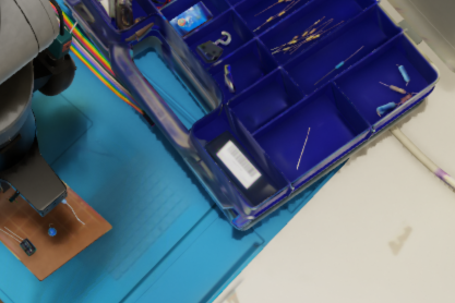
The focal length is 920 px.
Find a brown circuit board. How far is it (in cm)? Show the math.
Position in the image: (3, 210)
Edges: (12, 252), (74, 191)
Span in the image = sqrt((74 - 12)^2 + (252 - 191)^2) = 87 px
True span ≈ 7.2 cm
Distance = focal length * true span / span in the image = 920 * 7.2 / 87 = 76.1 cm
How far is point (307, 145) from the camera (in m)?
0.735
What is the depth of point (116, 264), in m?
0.750
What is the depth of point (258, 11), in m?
0.778
